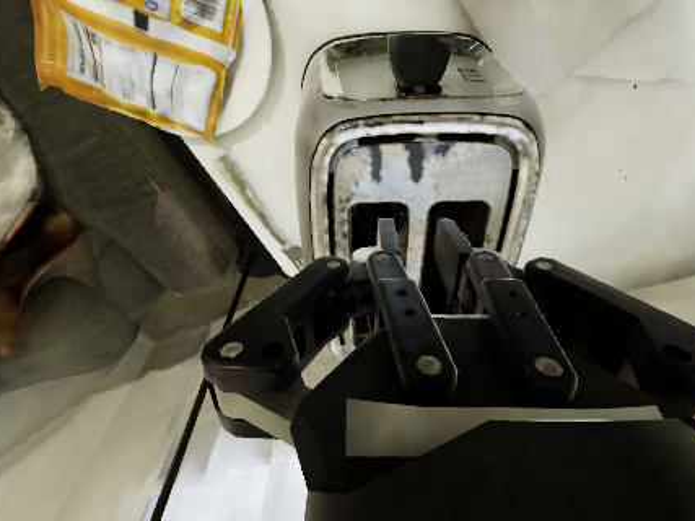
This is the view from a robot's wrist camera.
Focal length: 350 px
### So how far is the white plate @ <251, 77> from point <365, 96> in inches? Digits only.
6.8

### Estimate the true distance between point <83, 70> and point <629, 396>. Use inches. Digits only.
16.5

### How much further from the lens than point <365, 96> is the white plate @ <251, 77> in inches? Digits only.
4.8

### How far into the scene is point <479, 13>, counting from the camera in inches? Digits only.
10.6

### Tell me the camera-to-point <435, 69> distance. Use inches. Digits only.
8.0

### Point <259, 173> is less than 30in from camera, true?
yes

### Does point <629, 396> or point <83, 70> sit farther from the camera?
point <83, 70>

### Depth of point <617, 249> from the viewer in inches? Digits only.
17.4

